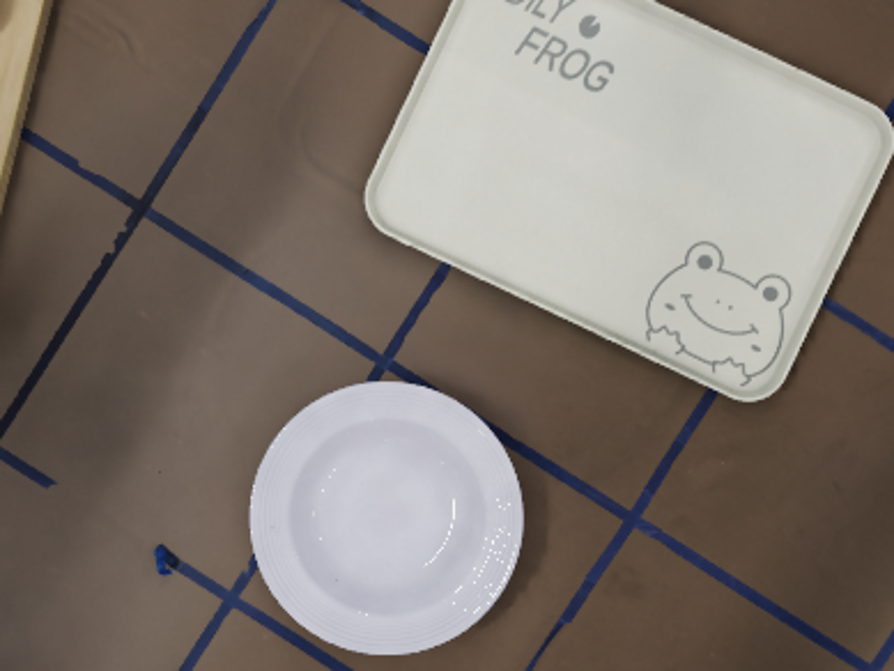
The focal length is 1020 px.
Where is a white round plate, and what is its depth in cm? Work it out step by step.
Location: (371, 518)
Edge pixels: (387, 381), (387, 654)
Span in the image = 654 - 381 = 273 px
Actual span ~ 22.0 cm
Distance = focal length * actual span / span in the image = 1020 * 22.0 / 273 = 82.2 cm
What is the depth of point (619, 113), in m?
0.845
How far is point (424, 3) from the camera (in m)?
0.851
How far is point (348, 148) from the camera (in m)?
0.853
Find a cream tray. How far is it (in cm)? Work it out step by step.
Location: (660, 118)
Edge pixels: (420, 70), (838, 268)
Span in the image = sqrt((838 - 420)**2 + (268 - 70)**2) = 463 px
Actual span ~ 38.2 cm
Distance = focal length * actual span / span in the image = 1020 * 38.2 / 463 = 84.2 cm
